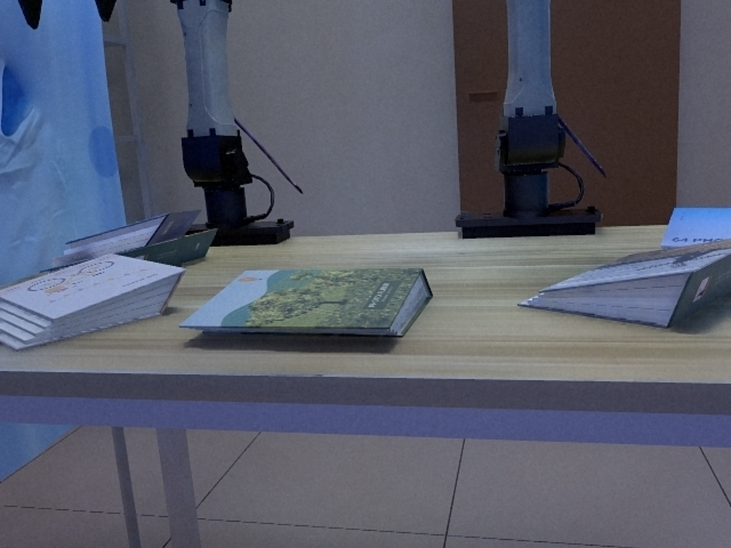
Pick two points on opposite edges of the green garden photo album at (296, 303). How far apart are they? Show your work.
Physical size ≈ 19.8 cm
Edge pixels: (207, 303), (428, 303)
Size in the image = 428 - 207 = 221 px
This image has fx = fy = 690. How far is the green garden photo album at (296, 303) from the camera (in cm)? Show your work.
Distance = focal length × physical size / size in the image = 690 × 19.8 / 221 = 61.8 cm
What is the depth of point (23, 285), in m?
0.72
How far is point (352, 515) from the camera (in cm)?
165.6
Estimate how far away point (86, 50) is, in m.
1.09
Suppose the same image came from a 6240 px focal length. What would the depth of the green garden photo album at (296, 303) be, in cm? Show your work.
Distance = focal length × physical size / size in the image = 6240 × 19.8 / 221 = 559.1 cm
